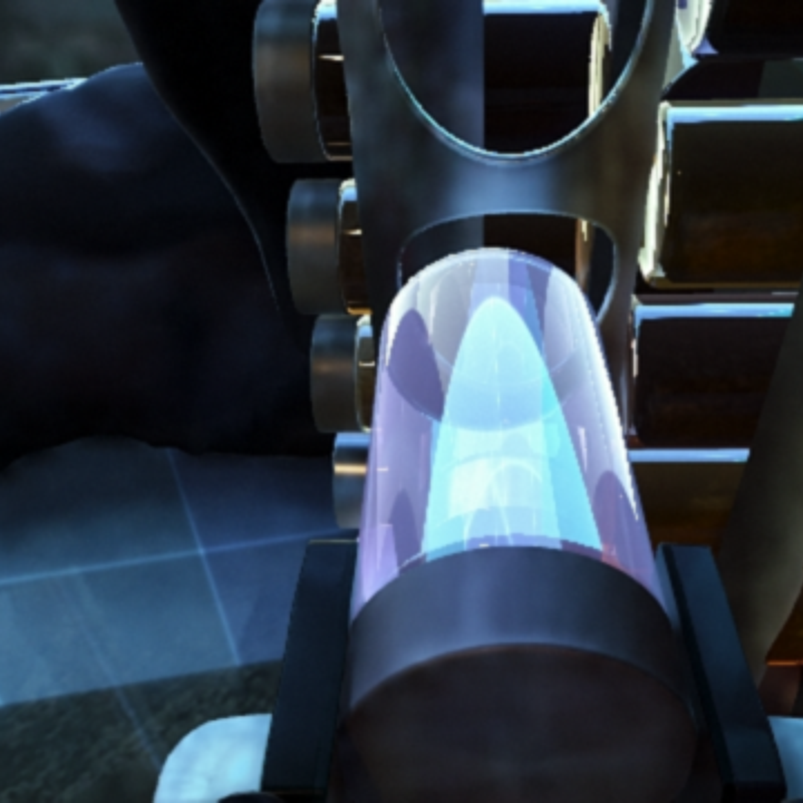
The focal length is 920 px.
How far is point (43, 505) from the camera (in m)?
0.453
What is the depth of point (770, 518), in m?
0.246
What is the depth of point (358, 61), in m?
0.166
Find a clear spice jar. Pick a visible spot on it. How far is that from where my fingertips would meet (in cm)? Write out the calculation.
Where the fingertips would meet: pixel (503, 582), depth: about 13.3 cm
Clear spice jar: pixel (529, 407), depth: about 13.0 cm
Ahead = object depth - fingertip depth = 13.0 - 13.3 = -0.3 cm
Right of the fingertips: about 0.4 cm
Down from the fingertips: about -2.5 cm
Total distance = sqrt(ahead^2 + right^2 + down^2) = sqrt((-0.3)^2 + 0.4^2 + (-2.5)^2) = 2.5 cm
